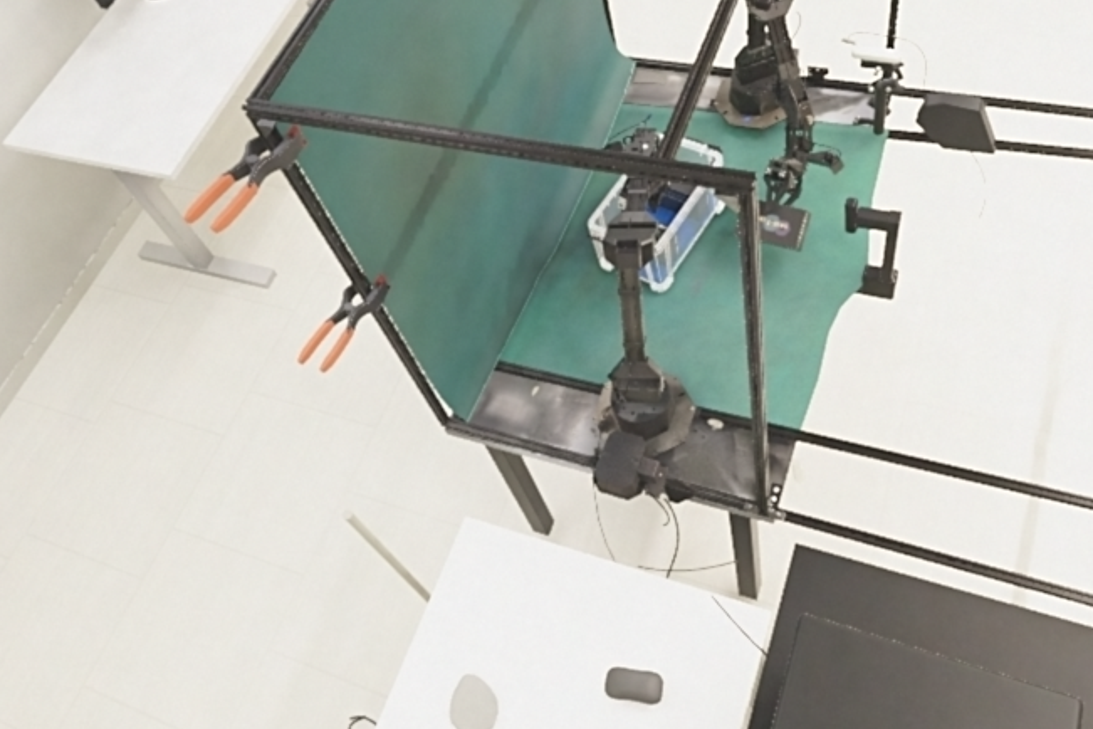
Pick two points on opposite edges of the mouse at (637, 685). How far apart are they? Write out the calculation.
Actual size ≈ 10.9 cm
Edge pixels: (604, 681), (662, 689)
Size in the image = √((662 − 604)² + (689 − 681)²) = 59 px
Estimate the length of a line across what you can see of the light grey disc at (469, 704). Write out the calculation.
Actual size ≈ 9.9 cm
Edge pixels: (450, 698), (498, 714)
Size in the image = √((498 − 450)² + (714 − 698)²) = 51 px
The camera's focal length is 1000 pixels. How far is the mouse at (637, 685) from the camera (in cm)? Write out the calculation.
Distance = focal length × actual size ÷ size in the image = 1000 × 10.9 ÷ 59 = 184.7 cm
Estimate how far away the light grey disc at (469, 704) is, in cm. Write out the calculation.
Distance = focal length × actual size ÷ size in the image = 1000 × 9.9 ÷ 51 = 194.1 cm
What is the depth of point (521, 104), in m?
2.245
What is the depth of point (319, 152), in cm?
157.9
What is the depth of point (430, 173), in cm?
192.4
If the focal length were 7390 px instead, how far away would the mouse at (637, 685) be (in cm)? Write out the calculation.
Distance = focal length × actual size ÷ size in the image = 7390 × 10.9 ÷ 59 = 1365.3 cm
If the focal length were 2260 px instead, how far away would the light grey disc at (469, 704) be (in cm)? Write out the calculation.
Distance = focal length × actual size ÷ size in the image = 2260 × 9.9 ÷ 51 = 438.7 cm
